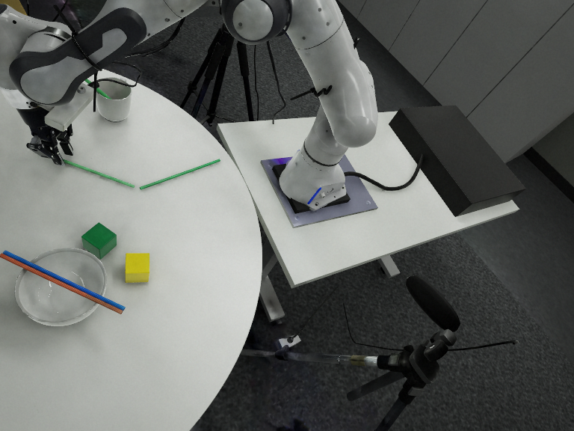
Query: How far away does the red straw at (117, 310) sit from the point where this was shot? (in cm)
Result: 70.7
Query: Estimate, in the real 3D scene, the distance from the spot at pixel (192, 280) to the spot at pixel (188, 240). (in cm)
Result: 11.0
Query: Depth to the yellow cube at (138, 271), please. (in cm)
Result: 80.2
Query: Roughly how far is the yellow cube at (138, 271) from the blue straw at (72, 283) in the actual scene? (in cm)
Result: 13.1
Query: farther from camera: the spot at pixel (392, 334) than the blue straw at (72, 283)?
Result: yep
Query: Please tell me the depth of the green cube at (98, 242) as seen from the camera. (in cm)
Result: 80.8
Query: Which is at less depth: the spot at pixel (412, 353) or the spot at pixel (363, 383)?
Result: spot at pixel (412, 353)
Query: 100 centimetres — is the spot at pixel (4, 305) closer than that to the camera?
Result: yep
